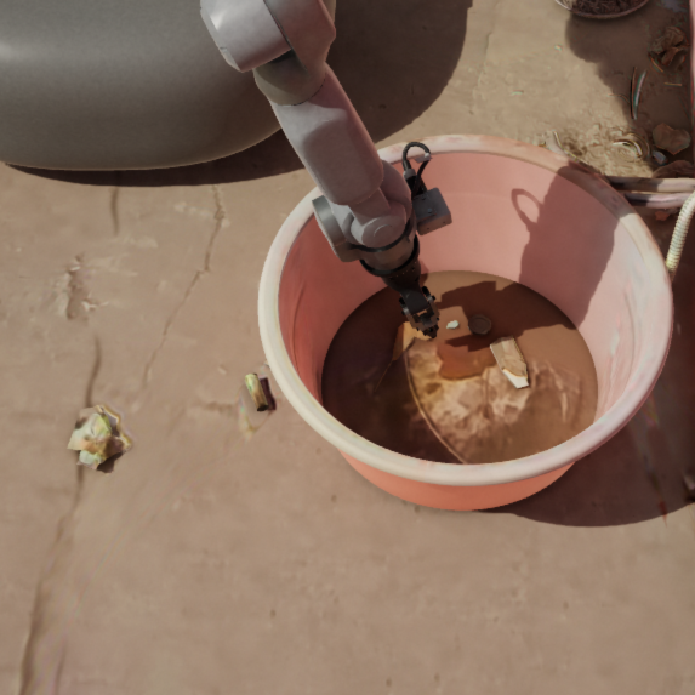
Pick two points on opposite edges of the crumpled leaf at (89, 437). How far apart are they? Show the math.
Physical span ≈ 5.5 cm
Edges: (71, 449), (110, 425)
Span in pixels = √((110 - 71)² + (449 - 425)²) = 46 px
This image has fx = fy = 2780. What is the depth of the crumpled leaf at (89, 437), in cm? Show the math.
Distance = focal length × physical span / span in pixels = 2780 × 5.5 / 46 = 332.4 cm
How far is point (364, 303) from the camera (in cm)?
339.6
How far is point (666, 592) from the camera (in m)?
3.205
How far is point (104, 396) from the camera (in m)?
3.338
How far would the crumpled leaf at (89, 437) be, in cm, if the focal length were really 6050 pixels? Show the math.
Distance = focal length × physical span / span in pixels = 6050 × 5.5 / 46 = 723.4 cm
